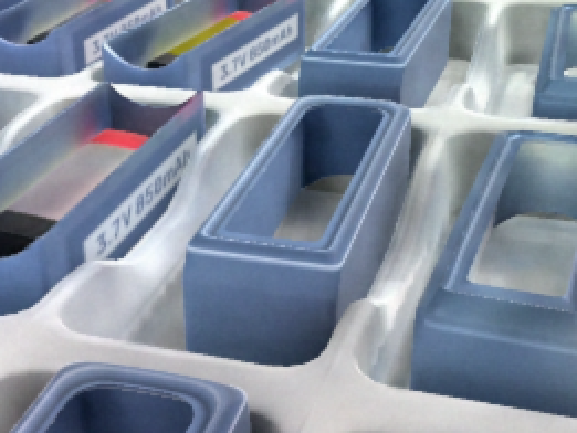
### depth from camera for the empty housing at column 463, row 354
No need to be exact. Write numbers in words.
fifteen centimetres

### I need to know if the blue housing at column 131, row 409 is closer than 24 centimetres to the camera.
yes

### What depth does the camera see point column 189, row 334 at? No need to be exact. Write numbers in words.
seventeen centimetres

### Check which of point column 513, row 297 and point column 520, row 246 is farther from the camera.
point column 520, row 246

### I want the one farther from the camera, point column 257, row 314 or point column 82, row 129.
point column 82, row 129

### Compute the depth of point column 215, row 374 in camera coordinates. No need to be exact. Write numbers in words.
fifteen centimetres

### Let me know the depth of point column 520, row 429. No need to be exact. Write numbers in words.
thirteen centimetres

